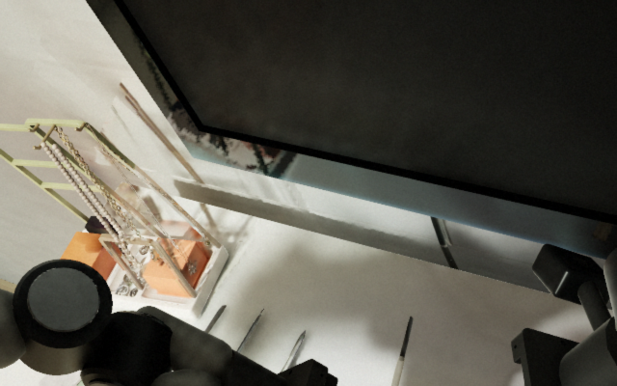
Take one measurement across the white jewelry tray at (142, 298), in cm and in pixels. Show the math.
Actual span: about 27.4 cm
Edge pixels: (7, 123), (202, 308)
Apparent span = sqrt((202 - 7)^2 + (308 - 123)^2) = 269 px
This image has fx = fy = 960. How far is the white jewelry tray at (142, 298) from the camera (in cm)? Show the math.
Distance from the camera = focal length * actual span / apparent span = 960 * 27.4 / 269 = 97.8 cm
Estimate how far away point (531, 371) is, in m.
0.58
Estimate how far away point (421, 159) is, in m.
0.80
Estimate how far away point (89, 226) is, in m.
1.07
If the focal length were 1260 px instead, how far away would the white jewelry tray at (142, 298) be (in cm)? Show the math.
Distance from the camera = focal length * actual span / apparent span = 1260 * 27.4 / 269 = 128.3 cm
